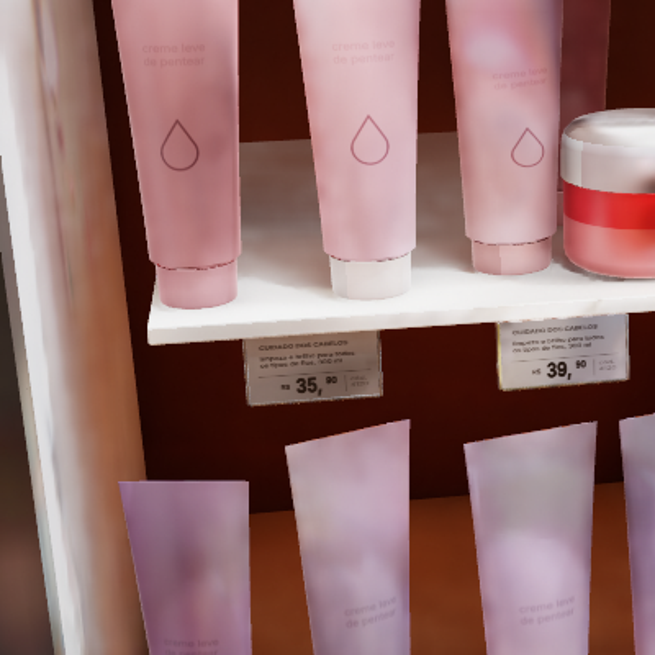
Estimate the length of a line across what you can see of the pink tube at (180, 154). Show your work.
True span ≈ 4.8 cm
Endpoints: (134, 155), (238, 153)
Span in pixels = √((238 - 134)² + (155 - 153)²) = 104 px
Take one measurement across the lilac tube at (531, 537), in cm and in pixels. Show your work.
True span ≈ 6.3 cm
Endpoints: (474, 537), (591, 537)
Span in pixels = 591 - 474 = 117 px
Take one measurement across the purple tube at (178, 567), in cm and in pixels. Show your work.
True span ≈ 5.9 cm
Endpoints: (134, 569), (248, 566)
Span in pixels = √((248 - 134)² + (569 - 566)²) = 114 px
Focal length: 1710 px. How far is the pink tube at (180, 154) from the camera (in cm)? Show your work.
Depth = focal length · true span / span in pixels = 1710 · 4.8 / 104 = 78.9 cm
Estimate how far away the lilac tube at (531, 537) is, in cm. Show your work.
Depth = focal length · true span / span in pixels = 1710 · 6.3 / 117 = 92.1 cm
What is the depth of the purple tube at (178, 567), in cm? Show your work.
Depth = focal length · true span / span in pixels = 1710 · 5.9 / 114 = 88.5 cm
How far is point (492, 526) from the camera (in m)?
0.86
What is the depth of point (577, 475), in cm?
87.7
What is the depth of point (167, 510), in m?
0.86
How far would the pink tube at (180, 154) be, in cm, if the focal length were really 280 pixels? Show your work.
Depth = focal length · true span / span in pixels = 280 · 4.8 / 104 = 12.9 cm
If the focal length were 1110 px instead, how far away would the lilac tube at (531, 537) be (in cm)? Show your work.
Depth = focal length · true span / span in pixels = 1110 · 6.3 / 117 = 59.8 cm
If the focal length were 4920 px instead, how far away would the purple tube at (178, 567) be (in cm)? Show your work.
Depth = focal length · true span / span in pixels = 4920 · 5.9 / 114 = 254.6 cm
